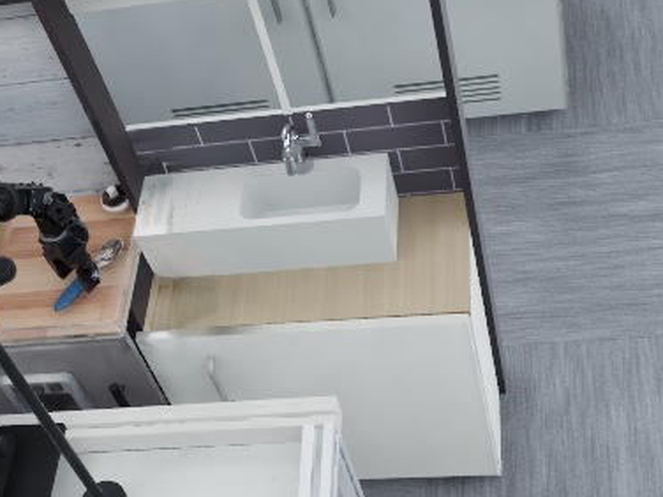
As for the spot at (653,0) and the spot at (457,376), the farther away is the spot at (653,0).
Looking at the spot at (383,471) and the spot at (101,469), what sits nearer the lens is the spot at (101,469).
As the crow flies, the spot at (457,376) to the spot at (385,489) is 36 centimetres.
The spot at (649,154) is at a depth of 235 centimetres.
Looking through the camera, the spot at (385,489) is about 202 centimetres away.
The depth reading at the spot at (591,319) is 214 centimetres.
